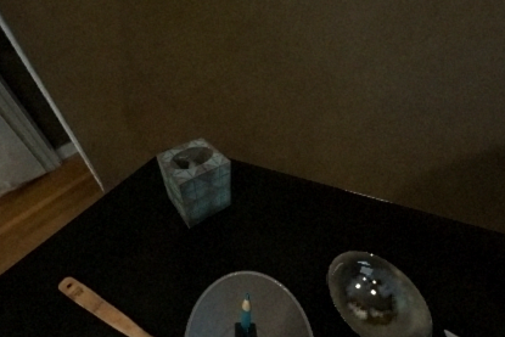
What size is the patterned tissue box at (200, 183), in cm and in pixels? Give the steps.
Actual size ~ 16.7 cm
Edges: (185, 143), (212, 215)
Size in the image = sqrt((212 - 185)**2 + (215 - 143)**2) = 77 px
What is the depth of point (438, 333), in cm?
28.5
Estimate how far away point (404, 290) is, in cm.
29.1
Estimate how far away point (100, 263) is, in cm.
37.0
